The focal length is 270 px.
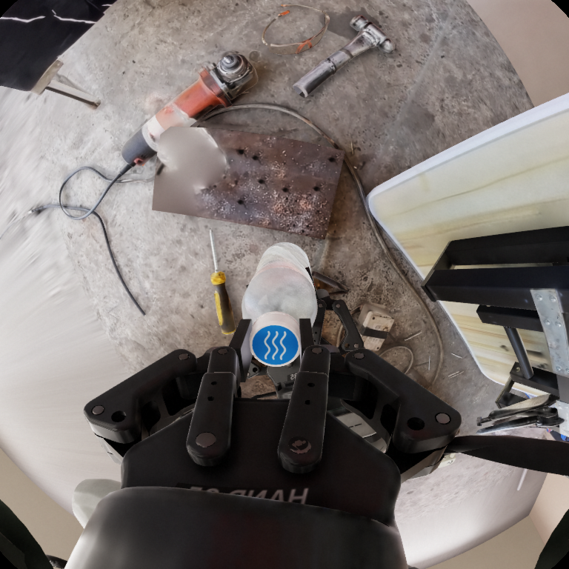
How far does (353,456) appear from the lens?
6.3 cm

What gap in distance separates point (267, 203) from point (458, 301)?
308 mm

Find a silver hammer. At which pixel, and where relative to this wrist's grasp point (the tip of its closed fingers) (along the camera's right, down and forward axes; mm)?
(318, 73), offset (64, -389, 193)

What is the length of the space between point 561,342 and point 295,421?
28.9 cm

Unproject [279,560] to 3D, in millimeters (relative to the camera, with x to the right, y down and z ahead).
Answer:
(-1, 36, 22)

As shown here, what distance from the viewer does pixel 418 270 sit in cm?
47.3

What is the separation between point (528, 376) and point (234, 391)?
0.467 metres

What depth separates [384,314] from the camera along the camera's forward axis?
48.3cm

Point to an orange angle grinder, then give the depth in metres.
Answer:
(238,76), 0.334 metres

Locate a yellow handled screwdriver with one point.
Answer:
[221,292]

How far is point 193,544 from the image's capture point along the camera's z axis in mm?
22

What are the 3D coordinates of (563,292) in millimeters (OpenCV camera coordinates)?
(227, 6, 134)

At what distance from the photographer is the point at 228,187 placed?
1.318 feet

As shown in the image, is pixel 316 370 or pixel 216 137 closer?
pixel 316 370

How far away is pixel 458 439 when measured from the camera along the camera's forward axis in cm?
6.4

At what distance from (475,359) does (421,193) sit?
0.477 metres

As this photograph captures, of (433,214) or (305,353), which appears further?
(433,214)

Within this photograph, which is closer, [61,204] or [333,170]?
[333,170]

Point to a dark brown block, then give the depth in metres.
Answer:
(254, 164), 0.390 metres

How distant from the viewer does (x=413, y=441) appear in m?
0.065

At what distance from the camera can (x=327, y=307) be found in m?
0.289
